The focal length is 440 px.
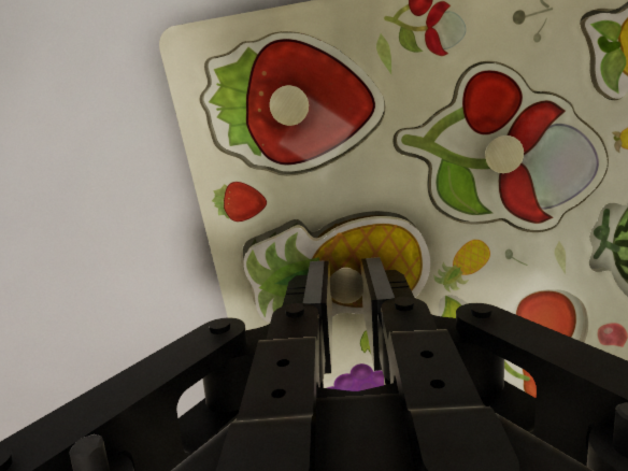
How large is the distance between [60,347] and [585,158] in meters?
0.221

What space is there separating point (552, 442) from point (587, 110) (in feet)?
0.374

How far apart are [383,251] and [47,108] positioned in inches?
5.28

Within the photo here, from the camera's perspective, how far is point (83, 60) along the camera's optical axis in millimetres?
158

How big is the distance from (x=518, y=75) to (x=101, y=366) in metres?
0.201

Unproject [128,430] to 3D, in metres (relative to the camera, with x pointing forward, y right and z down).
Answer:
(0.086, -0.034, 0.035)

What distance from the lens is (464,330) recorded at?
105mm

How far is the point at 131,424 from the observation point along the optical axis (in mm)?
87

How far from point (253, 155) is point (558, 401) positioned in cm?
11.7

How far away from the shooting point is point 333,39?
14.3 cm

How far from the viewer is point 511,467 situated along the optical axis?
0.055 m

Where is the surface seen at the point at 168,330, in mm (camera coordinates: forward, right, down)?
(189, -59, 38)

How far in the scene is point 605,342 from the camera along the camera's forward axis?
0.570 feet

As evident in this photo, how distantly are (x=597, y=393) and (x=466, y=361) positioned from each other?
0.101ft

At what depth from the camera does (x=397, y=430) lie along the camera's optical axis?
0.244ft

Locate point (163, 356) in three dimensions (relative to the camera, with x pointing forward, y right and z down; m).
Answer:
(0.101, -0.033, 0.026)

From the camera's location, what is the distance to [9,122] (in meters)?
0.166

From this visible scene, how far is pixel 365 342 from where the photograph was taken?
17.8cm
